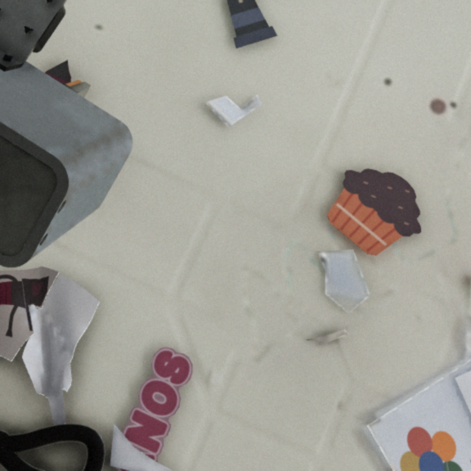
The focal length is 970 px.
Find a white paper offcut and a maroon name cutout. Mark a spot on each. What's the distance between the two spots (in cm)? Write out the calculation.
White paper offcut: at (132, 455), depth ≈ 46.3 cm
Maroon name cutout: at (145, 438), depth ≈ 46.7 cm
Offset across the image ≈ 1.0 cm
Depth offset = 46.7 − 46.3 = 0.4 cm
Total distance = √(offset across the image² + depth offset²) = √(1.0² + 0.4²) = 1.1 cm
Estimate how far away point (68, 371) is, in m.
0.46
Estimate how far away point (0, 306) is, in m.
0.47
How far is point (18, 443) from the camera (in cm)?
44.8
